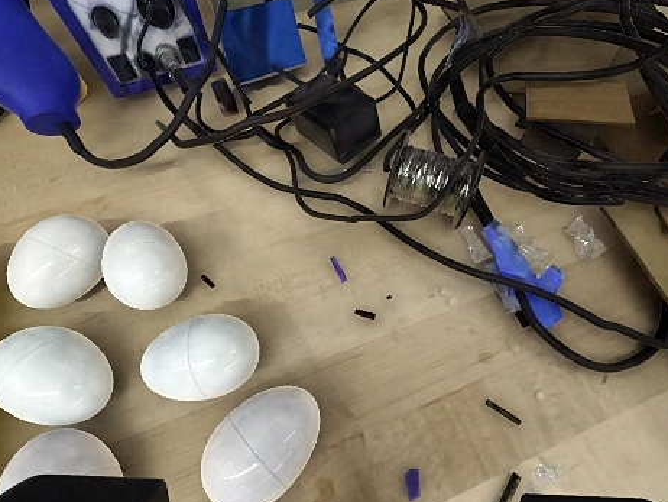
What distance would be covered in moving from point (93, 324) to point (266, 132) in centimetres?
19.8

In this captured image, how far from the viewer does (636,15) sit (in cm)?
28.5

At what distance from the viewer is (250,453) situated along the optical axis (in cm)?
12.8

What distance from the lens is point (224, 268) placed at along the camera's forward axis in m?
0.226

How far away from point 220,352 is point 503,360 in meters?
0.167

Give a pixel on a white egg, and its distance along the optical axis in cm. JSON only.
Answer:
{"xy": [61, 264], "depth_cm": 18.7}

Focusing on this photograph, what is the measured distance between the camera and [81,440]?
0.480 feet

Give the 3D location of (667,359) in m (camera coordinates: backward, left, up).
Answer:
(-0.188, -0.209, -0.069)

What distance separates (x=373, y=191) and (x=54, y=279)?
0.716 ft

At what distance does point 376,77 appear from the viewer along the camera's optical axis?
33.8 centimetres

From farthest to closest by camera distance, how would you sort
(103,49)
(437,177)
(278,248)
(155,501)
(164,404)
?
(103,49), (278,248), (437,177), (164,404), (155,501)

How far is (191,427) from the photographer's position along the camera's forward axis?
173mm

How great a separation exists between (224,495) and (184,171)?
238mm

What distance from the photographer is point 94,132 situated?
0.300 m

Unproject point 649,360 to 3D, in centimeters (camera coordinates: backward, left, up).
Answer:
(-18.8, -19.8, -7.0)

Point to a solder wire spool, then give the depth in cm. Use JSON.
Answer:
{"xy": [427, 181], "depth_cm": 21.2}

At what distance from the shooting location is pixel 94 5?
0.263 metres

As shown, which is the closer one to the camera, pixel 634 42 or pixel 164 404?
pixel 164 404

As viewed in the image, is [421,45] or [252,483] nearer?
[252,483]
